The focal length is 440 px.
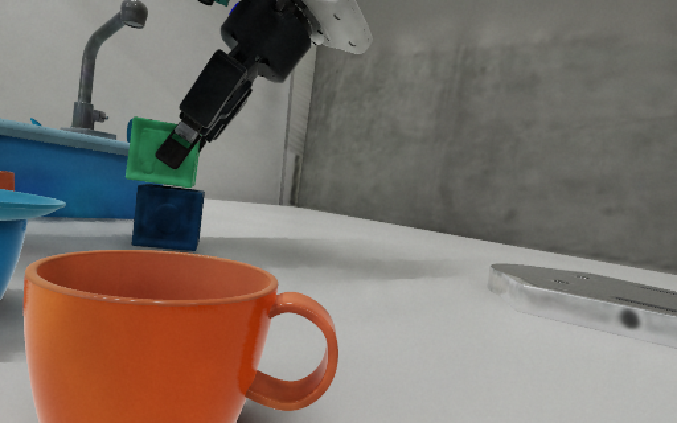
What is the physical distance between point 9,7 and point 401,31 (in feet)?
3.143

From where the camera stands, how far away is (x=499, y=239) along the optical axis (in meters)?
1.059

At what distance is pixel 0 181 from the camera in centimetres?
28.9

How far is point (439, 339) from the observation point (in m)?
0.231

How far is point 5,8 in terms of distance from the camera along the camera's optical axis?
2.992 ft

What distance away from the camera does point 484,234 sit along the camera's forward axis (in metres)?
1.084

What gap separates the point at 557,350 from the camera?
23.8 cm

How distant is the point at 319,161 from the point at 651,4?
96.3 cm

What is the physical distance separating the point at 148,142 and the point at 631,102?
3.053 feet

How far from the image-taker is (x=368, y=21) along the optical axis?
138.7 cm

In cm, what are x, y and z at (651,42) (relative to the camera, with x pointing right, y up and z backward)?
(62.3, 33.6, -87.3)

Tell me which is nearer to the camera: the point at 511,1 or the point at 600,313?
the point at 600,313

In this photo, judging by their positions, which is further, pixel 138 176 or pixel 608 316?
pixel 138 176

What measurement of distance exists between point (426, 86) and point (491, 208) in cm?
39.4

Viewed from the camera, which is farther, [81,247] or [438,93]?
[438,93]

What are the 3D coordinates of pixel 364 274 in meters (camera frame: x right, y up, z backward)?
(0.023, -0.056, -0.394)

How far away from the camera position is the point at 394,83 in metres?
1.301

